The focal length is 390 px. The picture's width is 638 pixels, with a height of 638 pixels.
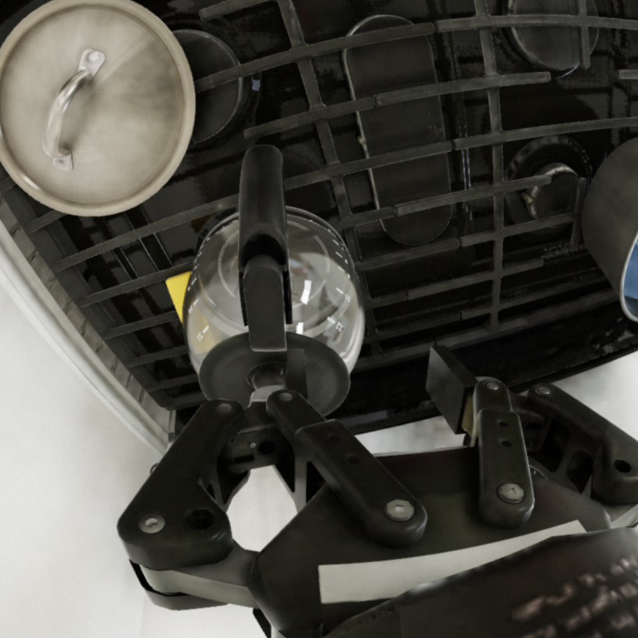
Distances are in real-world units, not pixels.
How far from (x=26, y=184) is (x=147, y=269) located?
0.167 meters

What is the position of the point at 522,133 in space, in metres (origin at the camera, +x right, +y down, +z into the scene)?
(0.181, -0.161, 0.288)

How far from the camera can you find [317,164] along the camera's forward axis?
1.191 ft

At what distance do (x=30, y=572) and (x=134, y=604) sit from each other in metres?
0.202

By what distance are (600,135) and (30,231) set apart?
627 mm

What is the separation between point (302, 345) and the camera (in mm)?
238

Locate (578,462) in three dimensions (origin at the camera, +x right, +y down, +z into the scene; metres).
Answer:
(0.085, 0.047, 0.103)

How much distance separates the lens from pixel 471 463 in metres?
0.091

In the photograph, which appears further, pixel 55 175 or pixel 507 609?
pixel 55 175

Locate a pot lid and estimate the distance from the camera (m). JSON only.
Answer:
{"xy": [90, 131], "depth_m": 0.241}

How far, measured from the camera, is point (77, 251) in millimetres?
365

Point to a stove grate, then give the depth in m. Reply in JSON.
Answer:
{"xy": [376, 360], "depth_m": 0.472}

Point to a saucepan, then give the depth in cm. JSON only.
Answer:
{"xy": [604, 214], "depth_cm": 29.6}

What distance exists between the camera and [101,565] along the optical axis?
1.286 feet

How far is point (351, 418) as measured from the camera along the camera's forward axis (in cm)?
47.0

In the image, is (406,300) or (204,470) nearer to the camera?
(204,470)

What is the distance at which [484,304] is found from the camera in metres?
0.468

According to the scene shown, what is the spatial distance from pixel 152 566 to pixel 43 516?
1.394 ft

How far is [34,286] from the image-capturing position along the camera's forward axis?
39.0 centimetres

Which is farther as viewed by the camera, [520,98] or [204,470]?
[520,98]
